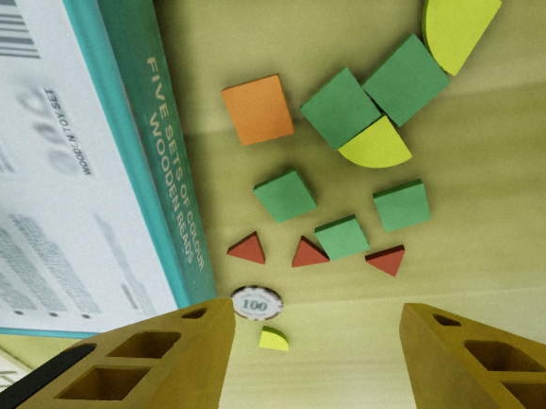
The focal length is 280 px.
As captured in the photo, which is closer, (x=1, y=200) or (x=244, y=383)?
(x=1, y=200)

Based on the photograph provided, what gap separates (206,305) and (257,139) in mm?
78

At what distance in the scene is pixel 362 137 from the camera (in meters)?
0.123

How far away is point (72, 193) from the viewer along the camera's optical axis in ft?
0.398

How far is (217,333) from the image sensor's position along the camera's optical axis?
0.252 feet

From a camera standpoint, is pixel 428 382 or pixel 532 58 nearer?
pixel 428 382

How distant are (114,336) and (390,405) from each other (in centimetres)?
35.0

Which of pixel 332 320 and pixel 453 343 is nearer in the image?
pixel 453 343

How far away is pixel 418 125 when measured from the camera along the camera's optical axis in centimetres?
12.2

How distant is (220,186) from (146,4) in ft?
0.266

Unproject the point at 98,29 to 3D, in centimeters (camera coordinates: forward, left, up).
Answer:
(8.4, 4.8, 4.9)

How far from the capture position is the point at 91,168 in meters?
0.113

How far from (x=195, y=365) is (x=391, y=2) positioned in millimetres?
130

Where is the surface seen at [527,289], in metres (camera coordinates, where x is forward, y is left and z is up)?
(0.175, -0.176, -0.058)

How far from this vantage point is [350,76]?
0.109 meters

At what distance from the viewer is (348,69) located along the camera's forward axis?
0.108 metres

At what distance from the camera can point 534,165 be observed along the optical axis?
0.411 feet
